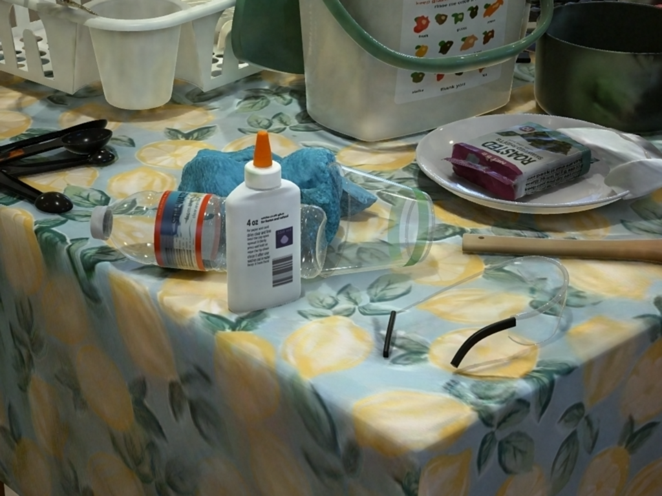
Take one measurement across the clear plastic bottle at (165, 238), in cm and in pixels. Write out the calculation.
Actual span ≈ 6.3 cm
Endpoints: (163, 266), (169, 190)
Span in pixels = sqrt((169 - 163)^2 + (266 - 190)^2) = 76 px
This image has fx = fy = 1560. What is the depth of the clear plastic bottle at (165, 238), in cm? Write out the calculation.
Depth = focal length * actual span / span in pixels = 1560 * 6.3 / 76 = 129.3 cm
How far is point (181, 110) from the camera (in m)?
1.641
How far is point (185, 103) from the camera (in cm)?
166.1
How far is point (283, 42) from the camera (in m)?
1.639
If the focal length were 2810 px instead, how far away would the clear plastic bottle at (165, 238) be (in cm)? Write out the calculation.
Depth = focal length * actual span / span in pixels = 2810 * 6.3 / 76 = 232.9 cm
